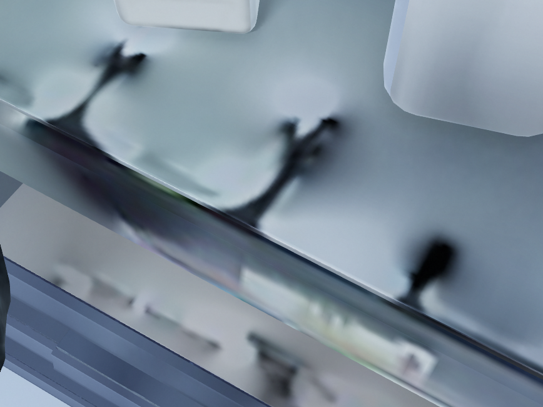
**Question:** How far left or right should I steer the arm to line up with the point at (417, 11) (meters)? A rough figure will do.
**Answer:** 0.04 right

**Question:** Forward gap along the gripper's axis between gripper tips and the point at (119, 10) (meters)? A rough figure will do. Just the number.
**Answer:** 0.25

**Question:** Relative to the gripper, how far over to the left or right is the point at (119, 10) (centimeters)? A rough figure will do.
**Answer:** 10 left

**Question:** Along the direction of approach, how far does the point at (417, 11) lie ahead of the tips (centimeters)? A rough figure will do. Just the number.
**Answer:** 18

